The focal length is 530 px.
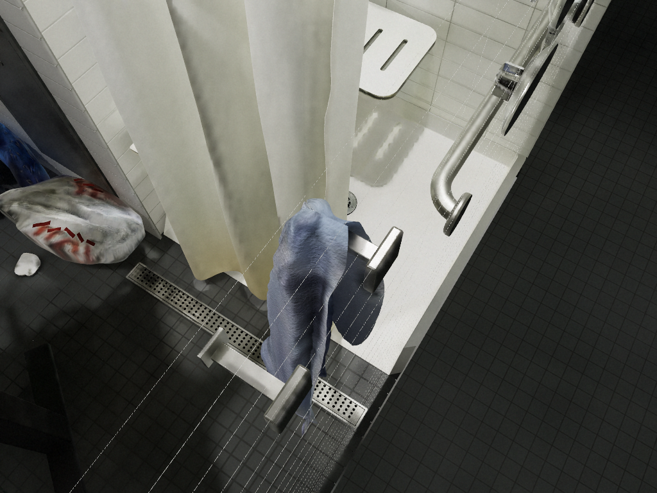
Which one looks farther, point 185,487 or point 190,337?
point 190,337

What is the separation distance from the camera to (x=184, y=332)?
1.748 m

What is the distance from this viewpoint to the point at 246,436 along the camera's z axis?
1.594m

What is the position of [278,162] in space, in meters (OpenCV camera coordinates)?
(-0.091, -0.151, 0.961)

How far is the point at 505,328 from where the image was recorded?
1745 millimetres

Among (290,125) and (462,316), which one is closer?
(290,125)

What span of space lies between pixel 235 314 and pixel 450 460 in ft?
2.651

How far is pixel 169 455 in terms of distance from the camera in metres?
1.572

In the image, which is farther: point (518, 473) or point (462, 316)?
point (462, 316)

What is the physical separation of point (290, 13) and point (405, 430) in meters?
1.284

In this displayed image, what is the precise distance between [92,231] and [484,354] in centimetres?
127.6

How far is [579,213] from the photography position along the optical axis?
194.8 centimetres

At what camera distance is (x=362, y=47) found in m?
0.747

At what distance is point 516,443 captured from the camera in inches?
62.20

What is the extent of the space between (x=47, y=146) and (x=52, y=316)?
0.564 m

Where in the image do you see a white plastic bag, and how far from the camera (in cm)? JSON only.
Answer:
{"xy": [101, 232], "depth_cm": 159.0}

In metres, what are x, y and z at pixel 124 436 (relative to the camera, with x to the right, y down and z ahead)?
(-0.612, 0.572, 1.597)

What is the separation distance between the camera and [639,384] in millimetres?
1658
